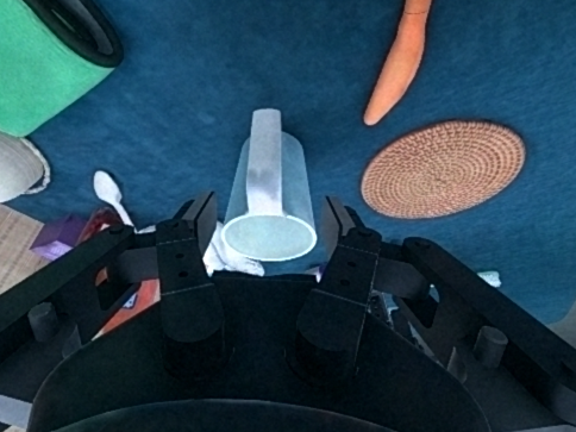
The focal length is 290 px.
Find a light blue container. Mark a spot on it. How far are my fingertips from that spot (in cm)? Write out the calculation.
Where the fingertips would meet: at (269, 213), depth ≈ 15.3 cm
Light blue container: at (276, 191), depth ≈ 19.5 cm
Forward = object depth - fingertip depth = 19.5 - 15.3 = 4.2 cm
Right of the fingertips ≈ 0.6 cm
Down from the fingertips ≈ -1.1 cm
Total distance = sqrt(forward^2 + right^2 + down^2) = sqrt(4.2^2 + 0.6^2 + (-1.1)^2) = 4.4 cm
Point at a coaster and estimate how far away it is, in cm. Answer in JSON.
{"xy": [480, 160], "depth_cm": 29.3}
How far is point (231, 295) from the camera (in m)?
0.076
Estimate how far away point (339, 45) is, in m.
0.219
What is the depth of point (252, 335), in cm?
6.5
